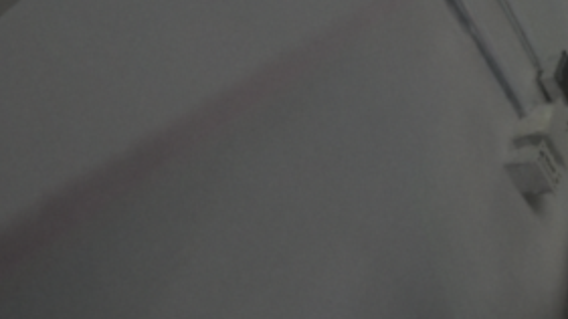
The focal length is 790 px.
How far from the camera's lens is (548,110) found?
5.859 ft

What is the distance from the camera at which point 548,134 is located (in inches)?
67.45

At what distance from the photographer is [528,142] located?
1.771 m

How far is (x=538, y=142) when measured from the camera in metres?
1.757

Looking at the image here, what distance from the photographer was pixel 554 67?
1.882 meters
